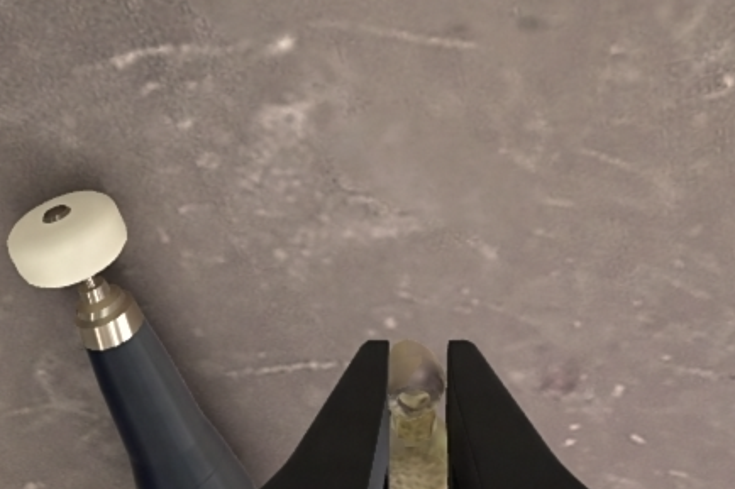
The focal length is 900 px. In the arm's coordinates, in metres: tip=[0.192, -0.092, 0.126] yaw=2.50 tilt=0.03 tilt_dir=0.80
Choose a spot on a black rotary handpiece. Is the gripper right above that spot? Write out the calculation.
Black rotary handpiece: at (126, 354)
Going straight down, the gripper lands at: (414, 146)
Error right in the image ≈ -0.056 m
Error up in the image ≈ -0.037 m
Image right, in the arm's axes = (cos(yaw), sin(yaw)) = (cos(2.50), sin(2.50)) = (-0.801, 0.598)
Image up, in the arm's axes = (-sin(yaw), cos(yaw)) = (-0.598, -0.801)
Move = error right * image right + error up * image up = -0.056 * (-0.801, 0.598) + (-0.037) * (-0.598, -0.801) = (0.067, -0.004) m
Goal = tip + move = (0.192, -0.092) + (0.067, -0.004) = (0.259, -0.096) m
Distance to move = sqrt(0.067^2 + (-0.004)^2) = 0.067 m
Lined up (within 0.02 m)? 0.067 >= 0.02, so no
